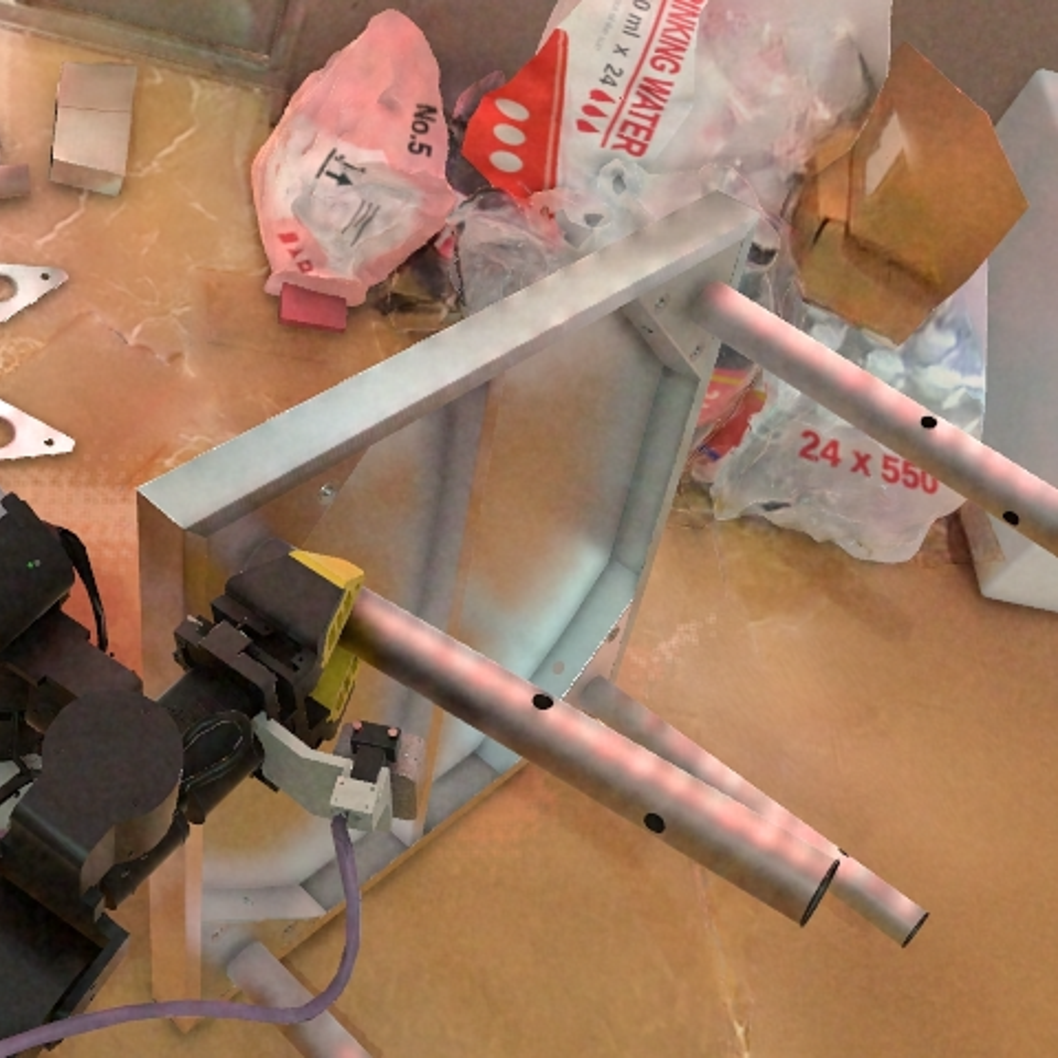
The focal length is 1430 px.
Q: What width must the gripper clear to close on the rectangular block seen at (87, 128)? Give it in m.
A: 0.08
